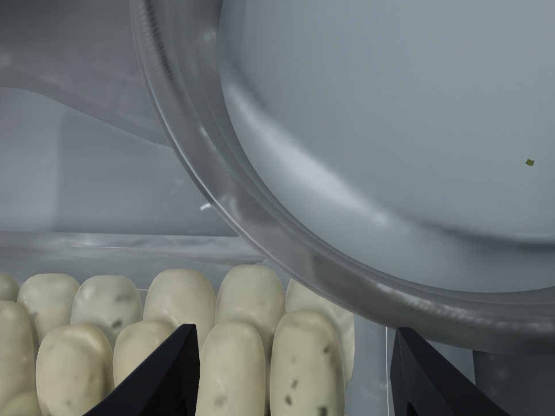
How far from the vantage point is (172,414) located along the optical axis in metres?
0.087

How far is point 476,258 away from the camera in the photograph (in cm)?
18.8

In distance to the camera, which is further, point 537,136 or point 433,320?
point 537,136

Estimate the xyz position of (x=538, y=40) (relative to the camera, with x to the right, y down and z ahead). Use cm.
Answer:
(10.8, -7.0, 21.0)

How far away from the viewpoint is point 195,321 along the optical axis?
229mm

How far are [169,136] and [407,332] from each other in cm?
8.7

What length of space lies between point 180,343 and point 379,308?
0.210 ft

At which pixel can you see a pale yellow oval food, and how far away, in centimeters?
(300, 359), 20.6 centimeters

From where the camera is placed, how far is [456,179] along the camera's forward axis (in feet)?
0.638

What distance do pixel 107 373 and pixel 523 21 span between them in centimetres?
22.7

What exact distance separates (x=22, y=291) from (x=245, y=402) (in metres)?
0.117

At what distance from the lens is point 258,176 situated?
7.61 inches

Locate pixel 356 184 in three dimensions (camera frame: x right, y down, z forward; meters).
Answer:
(0.030, -0.009, 0.194)

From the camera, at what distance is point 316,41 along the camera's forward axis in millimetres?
210

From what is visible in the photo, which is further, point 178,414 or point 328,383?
point 328,383

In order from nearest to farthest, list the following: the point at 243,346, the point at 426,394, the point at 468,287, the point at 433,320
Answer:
the point at 426,394, the point at 433,320, the point at 468,287, the point at 243,346

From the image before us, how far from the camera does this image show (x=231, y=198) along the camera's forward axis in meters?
0.145

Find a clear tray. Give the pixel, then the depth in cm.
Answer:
[210, 246], 24.3 cm

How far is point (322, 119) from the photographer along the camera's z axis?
0.200 meters
